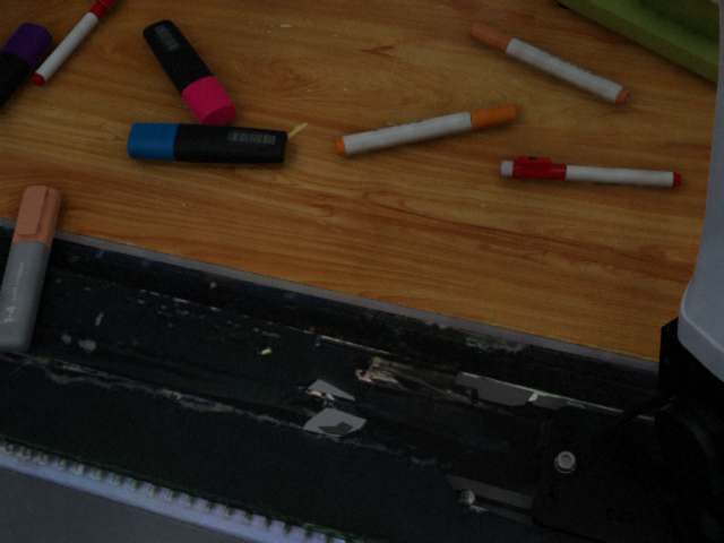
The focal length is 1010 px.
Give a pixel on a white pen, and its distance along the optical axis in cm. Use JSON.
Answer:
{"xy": [61, 55], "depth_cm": 73.2}

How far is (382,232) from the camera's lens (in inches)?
25.20

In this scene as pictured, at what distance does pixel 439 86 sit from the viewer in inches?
27.81

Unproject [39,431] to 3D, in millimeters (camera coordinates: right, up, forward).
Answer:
(-182, -90, 571)

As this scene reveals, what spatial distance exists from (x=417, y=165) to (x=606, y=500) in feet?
0.832

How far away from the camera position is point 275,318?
24.62 inches

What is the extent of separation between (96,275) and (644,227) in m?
0.349

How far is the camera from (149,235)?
64.9 centimetres

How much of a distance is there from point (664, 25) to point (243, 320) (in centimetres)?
35.6

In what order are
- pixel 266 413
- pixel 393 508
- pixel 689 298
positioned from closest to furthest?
pixel 689 298 → pixel 393 508 → pixel 266 413

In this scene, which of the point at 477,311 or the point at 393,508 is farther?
the point at 477,311

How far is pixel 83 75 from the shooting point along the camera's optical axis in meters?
0.732

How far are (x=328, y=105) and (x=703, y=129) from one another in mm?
253

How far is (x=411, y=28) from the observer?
739 mm

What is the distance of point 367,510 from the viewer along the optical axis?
0.535m

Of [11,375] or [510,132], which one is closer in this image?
[11,375]

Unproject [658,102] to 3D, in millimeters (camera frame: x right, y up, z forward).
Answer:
(202, 115, 687)

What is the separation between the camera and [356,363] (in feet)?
1.926
